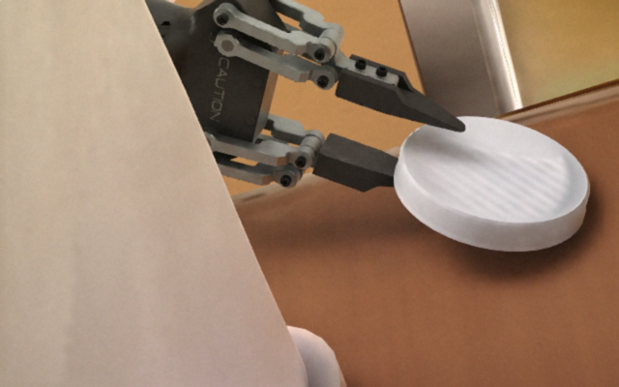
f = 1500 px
[request] What distance is the lid near (511, 166) from the camera at in millimetres? Format: JSON
[reply] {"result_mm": 680}
[request] Quick one: depth of the spot at (23, 193) in millimetres? Format: JSON
[reply] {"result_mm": 308}
[request] How far apart are the spot at (23, 193) and the lid near (511, 166) in real space, point to point in millimetres? Format: JSON
[reply] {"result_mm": 402}
[request] What's the distance from my viewpoint to the spot at (306, 21) in millimetres? Format: JSON
[reply] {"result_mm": 676}
[request] Measured from the camera, is the spot at (48, 340) farther than the spot at (250, 1)? Format: JSON
[reply] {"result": false}
